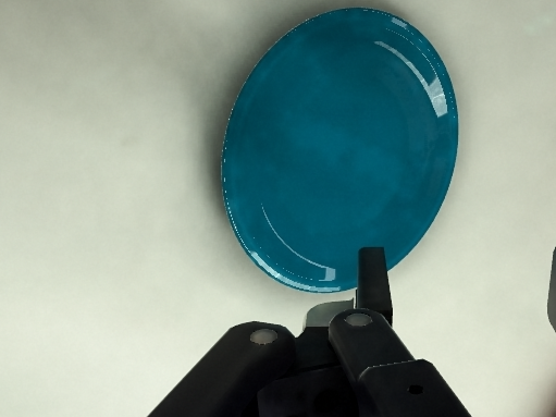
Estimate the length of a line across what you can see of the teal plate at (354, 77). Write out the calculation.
Physical span ≈ 9.8 cm
Opposite edges: (293, 288), (385, 12)
Span in pixels = √((385 - 293)² + (288 - 12)²) = 291 px
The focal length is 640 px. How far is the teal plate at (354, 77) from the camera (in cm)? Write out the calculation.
Depth = focal length · physical span / span in pixels = 640 · 9.8 / 291 = 21.6 cm
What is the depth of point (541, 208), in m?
0.293
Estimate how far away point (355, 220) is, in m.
0.237
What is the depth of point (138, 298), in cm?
21.0
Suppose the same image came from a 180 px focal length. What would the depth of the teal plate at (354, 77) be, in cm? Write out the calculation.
Depth = focal length · physical span / span in pixels = 180 · 9.8 / 291 = 6.1 cm
